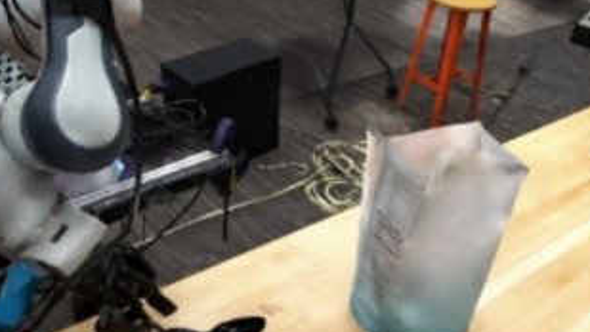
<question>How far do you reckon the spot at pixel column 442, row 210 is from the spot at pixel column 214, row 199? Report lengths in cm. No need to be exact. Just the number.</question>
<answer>203</answer>
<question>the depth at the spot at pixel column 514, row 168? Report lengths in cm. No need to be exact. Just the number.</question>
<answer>78</answer>
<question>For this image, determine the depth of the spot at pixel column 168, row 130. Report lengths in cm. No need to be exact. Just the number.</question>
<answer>143</answer>
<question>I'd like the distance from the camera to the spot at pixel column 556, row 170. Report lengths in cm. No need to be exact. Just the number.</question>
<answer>131</answer>
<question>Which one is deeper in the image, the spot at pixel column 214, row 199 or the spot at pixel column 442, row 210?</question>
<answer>spot at pixel column 214, row 199</answer>
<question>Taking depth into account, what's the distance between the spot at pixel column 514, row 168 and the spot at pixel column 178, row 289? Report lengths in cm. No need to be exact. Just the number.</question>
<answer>48</answer>
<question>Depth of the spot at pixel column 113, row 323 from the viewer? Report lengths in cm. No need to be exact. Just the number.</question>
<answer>74</answer>
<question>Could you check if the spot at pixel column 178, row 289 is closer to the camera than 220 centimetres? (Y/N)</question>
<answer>Y</answer>
